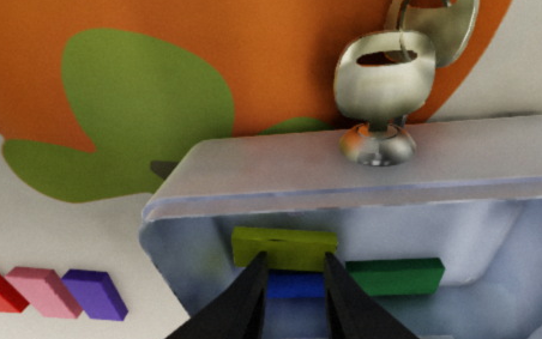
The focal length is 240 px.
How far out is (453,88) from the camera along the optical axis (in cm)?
6.9

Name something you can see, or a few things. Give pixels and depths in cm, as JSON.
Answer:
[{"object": "yellow domino", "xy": [245, 246], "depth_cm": 10.3}, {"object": "purple domino", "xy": [95, 290], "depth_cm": 14.3}, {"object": "green domino", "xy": [428, 276], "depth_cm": 10.2}, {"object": "pink domino", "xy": [53, 301], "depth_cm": 15.4}]

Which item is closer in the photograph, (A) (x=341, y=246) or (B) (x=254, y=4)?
(B) (x=254, y=4)

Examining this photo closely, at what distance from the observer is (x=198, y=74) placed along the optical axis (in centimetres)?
7.8

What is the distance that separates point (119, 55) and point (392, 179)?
0.09 m

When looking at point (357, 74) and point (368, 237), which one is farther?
point (368, 237)

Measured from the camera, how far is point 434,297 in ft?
0.36

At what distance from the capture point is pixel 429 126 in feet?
0.22

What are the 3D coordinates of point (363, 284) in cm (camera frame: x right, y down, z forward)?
(4.7, 5.6, 11.0)

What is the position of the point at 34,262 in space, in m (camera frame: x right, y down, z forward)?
(-0.126, 0.051, 0.145)

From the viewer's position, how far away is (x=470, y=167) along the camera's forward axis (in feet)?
0.16

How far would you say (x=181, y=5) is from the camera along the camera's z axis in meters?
0.07

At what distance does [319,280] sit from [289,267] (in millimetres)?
17

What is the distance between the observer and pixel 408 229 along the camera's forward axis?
0.10 metres

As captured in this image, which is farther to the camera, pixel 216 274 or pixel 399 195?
pixel 216 274

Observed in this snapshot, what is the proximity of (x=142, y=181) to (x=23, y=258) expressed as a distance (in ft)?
0.32

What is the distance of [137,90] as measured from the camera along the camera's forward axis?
8.3cm

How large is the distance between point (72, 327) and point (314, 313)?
18.6cm
